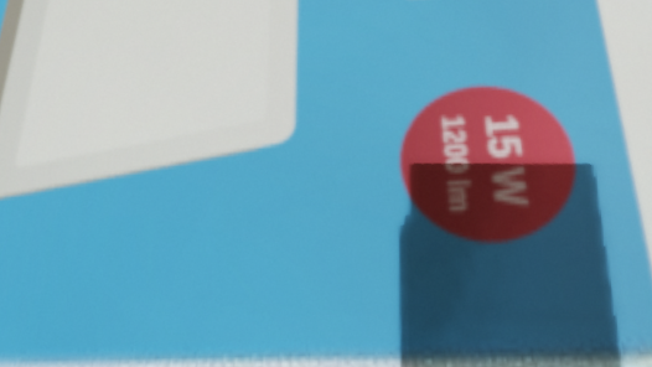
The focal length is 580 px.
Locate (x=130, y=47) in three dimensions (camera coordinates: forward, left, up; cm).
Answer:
(10.8, 3.6, 2.4)

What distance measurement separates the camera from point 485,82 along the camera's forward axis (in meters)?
0.098

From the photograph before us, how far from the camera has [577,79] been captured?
0.096 meters

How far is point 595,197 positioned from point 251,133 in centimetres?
5.6

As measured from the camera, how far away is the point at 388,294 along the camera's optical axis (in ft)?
0.276

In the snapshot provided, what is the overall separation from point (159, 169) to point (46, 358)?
0.112 ft

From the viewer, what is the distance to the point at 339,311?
84mm

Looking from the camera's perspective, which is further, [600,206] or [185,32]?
[185,32]

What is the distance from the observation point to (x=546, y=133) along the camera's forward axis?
0.304 ft

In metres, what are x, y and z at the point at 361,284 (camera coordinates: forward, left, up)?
(0.085, -0.005, -0.015)

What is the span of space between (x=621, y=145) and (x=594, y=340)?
3.1 centimetres

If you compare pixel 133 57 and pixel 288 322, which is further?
pixel 133 57

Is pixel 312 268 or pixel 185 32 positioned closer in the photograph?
pixel 312 268

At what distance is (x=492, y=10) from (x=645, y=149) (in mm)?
35

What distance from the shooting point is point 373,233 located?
0.290 feet

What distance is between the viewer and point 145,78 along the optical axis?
0.345 feet

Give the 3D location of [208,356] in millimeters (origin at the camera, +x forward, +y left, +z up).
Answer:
(83, 17, -25)

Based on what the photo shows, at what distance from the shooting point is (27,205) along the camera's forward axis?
97mm

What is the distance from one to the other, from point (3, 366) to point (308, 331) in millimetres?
46

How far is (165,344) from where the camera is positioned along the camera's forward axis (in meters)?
0.084

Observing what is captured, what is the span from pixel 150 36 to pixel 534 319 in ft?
0.270
